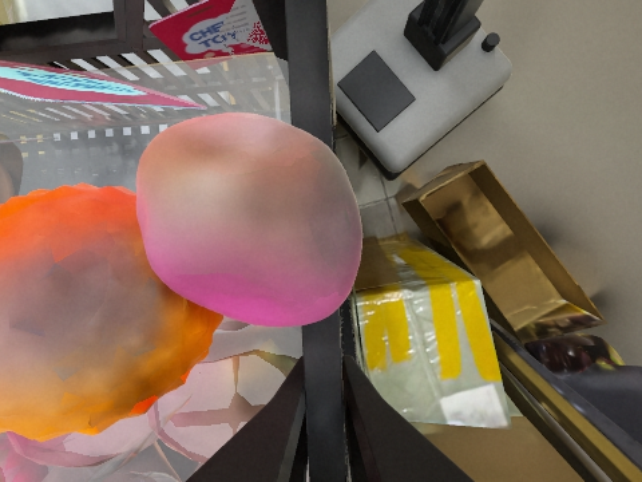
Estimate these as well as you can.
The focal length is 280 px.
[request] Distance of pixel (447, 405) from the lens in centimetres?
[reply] 64.6cm
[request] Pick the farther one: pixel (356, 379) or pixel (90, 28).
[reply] pixel (90, 28)
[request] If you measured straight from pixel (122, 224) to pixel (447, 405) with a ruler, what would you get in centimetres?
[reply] 77.1cm
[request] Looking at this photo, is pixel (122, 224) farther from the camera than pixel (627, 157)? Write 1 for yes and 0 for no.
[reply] 0
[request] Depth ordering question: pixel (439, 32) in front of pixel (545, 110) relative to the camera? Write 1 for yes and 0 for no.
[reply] 1
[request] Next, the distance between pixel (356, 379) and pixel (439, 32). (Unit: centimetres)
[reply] 91.3cm
